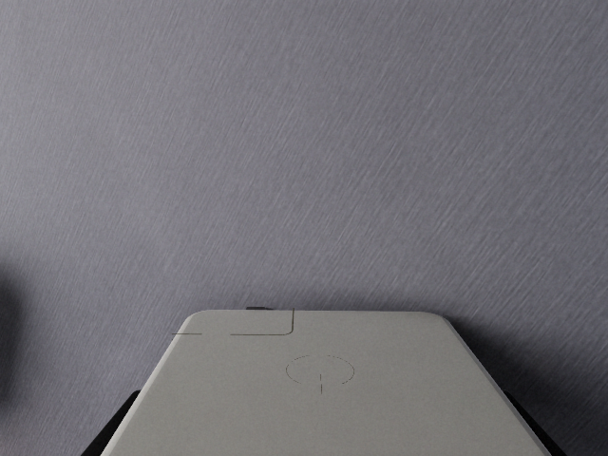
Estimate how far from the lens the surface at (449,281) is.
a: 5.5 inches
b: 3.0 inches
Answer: a: 5.5 inches
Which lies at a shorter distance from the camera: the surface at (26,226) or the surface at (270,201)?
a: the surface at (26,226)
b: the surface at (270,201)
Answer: b: the surface at (270,201)
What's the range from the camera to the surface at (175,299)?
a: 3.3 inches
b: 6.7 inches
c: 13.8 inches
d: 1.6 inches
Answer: b: 6.7 inches
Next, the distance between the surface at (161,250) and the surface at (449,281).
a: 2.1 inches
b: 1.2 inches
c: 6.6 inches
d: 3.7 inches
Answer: d: 3.7 inches
